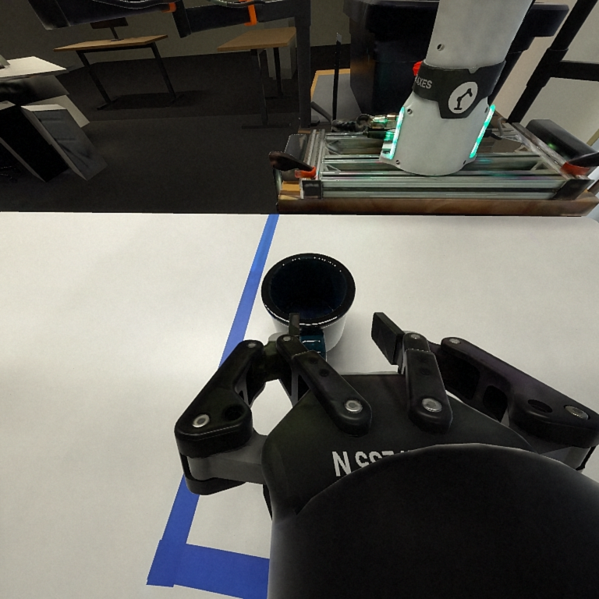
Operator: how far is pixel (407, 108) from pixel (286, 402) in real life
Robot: 51.9 centimetres
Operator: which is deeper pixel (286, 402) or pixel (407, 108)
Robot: pixel (407, 108)
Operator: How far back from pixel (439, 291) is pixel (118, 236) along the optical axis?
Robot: 13.0 centimetres
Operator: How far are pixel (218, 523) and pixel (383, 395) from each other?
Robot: 23.5 centimetres
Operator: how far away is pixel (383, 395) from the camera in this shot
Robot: 8.4 centimetres
